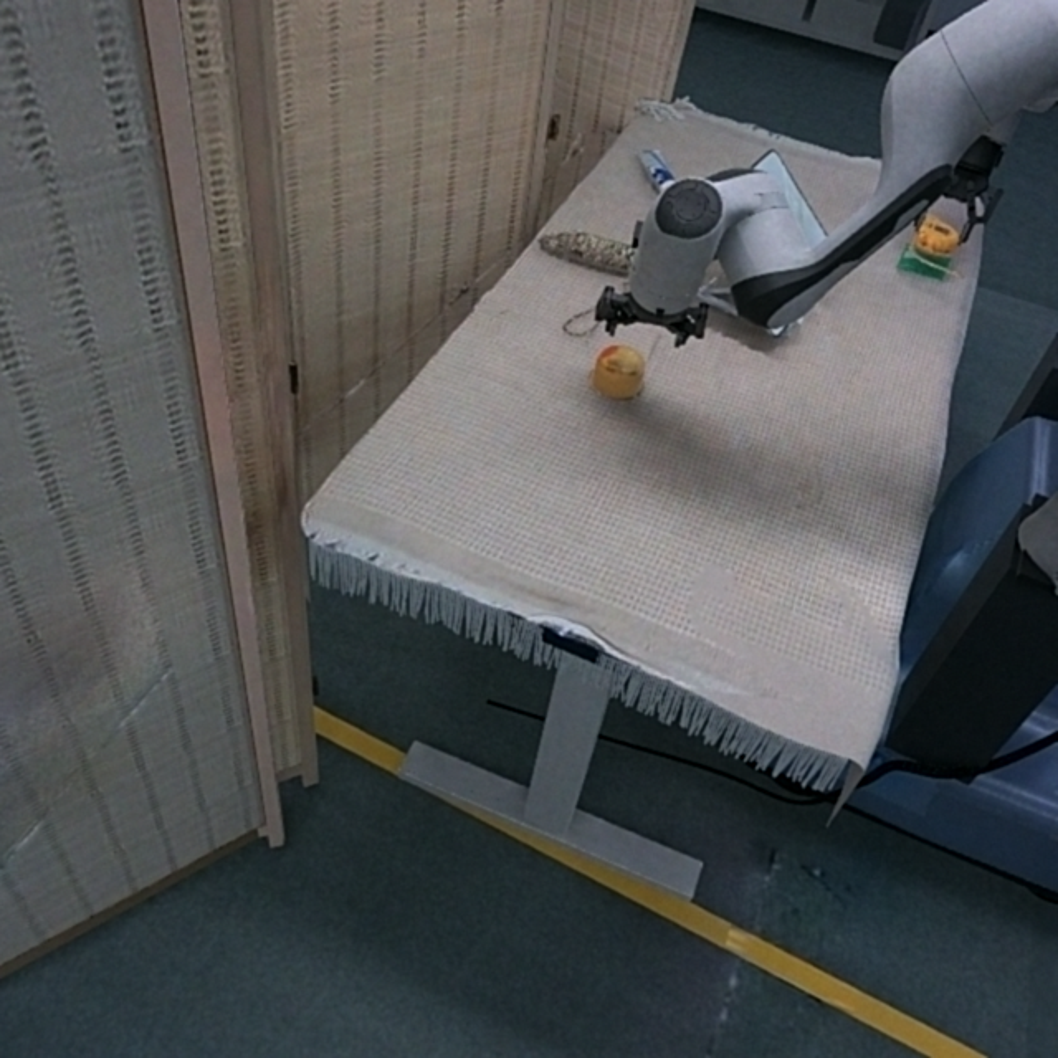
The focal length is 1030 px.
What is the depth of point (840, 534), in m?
1.337
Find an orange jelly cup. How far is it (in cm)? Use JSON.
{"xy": [604, 377], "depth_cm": 145.6}
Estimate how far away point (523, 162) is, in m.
1.726
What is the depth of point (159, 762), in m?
1.397
